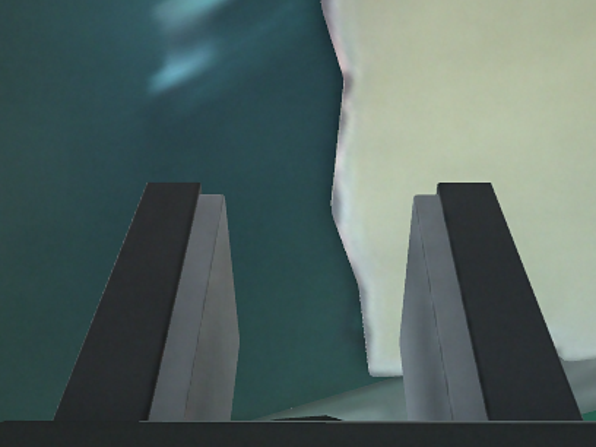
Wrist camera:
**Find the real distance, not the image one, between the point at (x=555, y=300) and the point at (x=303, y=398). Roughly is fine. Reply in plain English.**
Going straight from the point at (x=555, y=300) to the point at (x=303, y=398) covers 3 inches.

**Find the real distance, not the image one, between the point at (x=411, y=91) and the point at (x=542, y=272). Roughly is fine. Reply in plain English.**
Going straight from the point at (x=411, y=91) to the point at (x=542, y=272) covers 2 inches.

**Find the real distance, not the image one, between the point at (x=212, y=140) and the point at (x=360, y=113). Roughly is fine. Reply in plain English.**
Going straight from the point at (x=212, y=140) to the point at (x=360, y=113) covers 1 inch.

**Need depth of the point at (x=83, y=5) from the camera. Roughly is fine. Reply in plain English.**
Seen from the camera, the point at (x=83, y=5) lies at a depth of 5 inches.

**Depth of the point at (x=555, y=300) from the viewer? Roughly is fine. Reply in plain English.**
The image puts the point at (x=555, y=300) at a depth of 7 inches.

